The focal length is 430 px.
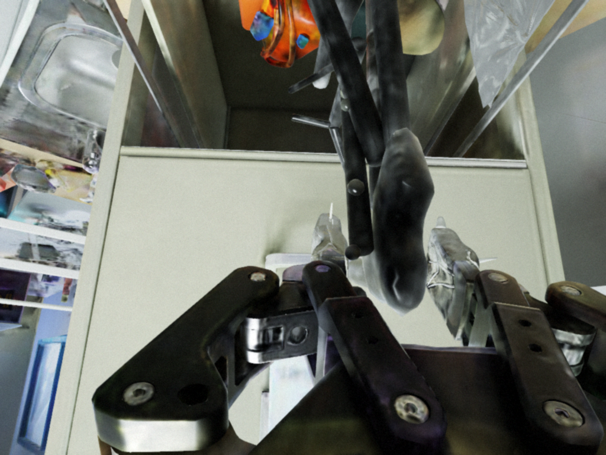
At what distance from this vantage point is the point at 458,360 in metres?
0.09

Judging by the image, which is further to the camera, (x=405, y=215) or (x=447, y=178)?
(x=447, y=178)

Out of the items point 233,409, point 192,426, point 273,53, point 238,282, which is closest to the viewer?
point 192,426

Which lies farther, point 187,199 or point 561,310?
point 187,199

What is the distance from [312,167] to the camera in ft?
1.21

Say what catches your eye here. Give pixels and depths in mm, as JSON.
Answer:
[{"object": "black tripod", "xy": [390, 153], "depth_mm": 129}]

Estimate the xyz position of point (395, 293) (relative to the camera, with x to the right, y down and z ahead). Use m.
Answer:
(0.027, 0.019, 0.125)

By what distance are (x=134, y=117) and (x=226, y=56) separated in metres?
0.34

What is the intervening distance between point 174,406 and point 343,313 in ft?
0.13

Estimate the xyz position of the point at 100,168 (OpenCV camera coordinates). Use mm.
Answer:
(-169, -49, 363)

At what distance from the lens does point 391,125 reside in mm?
145

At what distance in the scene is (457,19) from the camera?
50.4 cm

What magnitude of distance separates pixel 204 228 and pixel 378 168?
0.673 feet

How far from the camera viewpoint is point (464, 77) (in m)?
0.48

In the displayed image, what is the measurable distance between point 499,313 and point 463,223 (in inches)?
10.61

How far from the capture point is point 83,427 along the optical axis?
0.981 feet

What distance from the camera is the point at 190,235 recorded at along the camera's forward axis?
346 mm

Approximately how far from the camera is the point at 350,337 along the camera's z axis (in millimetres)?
89
